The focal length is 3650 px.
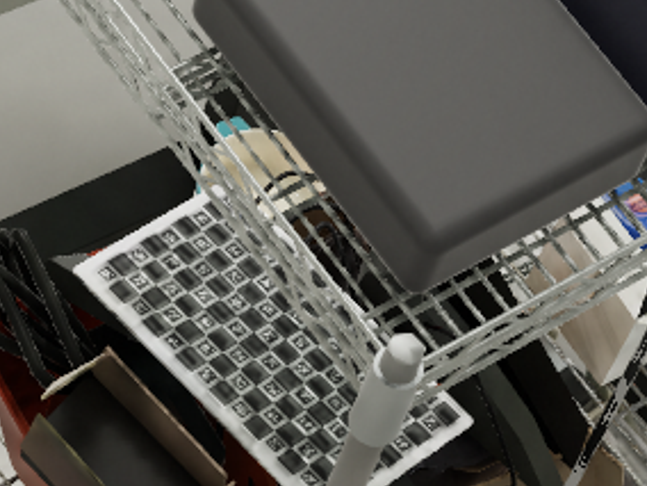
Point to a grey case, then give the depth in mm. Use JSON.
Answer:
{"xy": [402, 42], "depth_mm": 2382}

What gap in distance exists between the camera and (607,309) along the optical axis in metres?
3.296

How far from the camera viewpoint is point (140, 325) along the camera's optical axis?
2.923 meters

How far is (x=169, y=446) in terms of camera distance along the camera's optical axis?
2914 mm

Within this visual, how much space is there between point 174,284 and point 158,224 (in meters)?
0.062

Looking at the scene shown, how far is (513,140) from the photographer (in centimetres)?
235.9

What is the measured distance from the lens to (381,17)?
2.389 m

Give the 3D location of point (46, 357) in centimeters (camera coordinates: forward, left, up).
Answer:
(296.2, 22.5, -9.2)

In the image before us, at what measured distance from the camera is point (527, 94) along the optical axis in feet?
7.809

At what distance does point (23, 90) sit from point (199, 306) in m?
1.386

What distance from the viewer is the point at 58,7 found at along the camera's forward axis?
14.353 feet

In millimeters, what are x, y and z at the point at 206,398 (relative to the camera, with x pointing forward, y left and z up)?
(2900, 93, -123)

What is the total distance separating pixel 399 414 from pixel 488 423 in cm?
71.8

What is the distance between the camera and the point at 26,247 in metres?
2.939

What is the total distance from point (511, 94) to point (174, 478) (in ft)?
2.127
